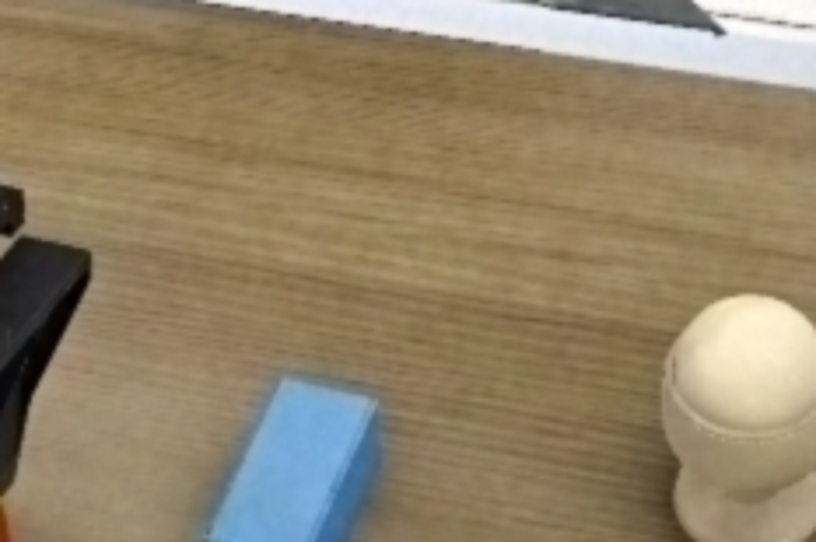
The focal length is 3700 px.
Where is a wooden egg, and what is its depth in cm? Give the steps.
Location: (761, 344)
Opposite edges: (751, 294), (751, 433)
Apparent span = 433 - 294 = 139 px
Actual span ≈ 3.8 cm
Depth = focal length × actual span / apparent span = 3700 × 3.8 / 139 = 101.2 cm
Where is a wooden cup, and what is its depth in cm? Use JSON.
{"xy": [726, 505], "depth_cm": 104.1}
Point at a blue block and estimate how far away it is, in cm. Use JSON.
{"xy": [285, 519], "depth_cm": 102.7}
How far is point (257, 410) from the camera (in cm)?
109.5
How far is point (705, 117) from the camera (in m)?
1.164
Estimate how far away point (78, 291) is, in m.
0.965
